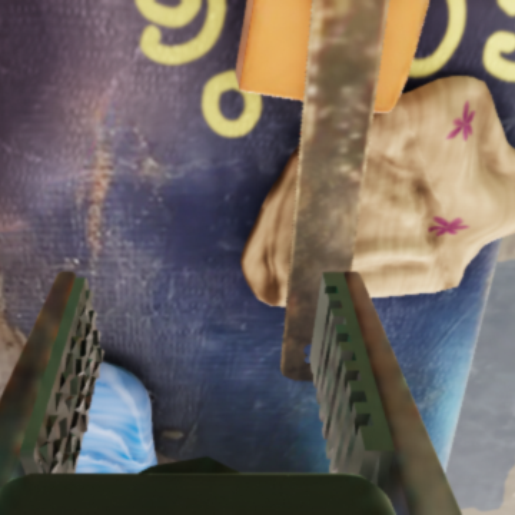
The hand is nearer to either the spot at (x=435, y=79) or the orange wooden block located at (x=272, y=23), and that one is the orange wooden block located at (x=272, y=23).
The gripper's remaining advance to be level with the spot at (x=89, y=168) is 13.5 centimetres.
In the left-right direction, the spot at (x=89, y=168) is displaced from the claw by 5.5 centimetres to the left.
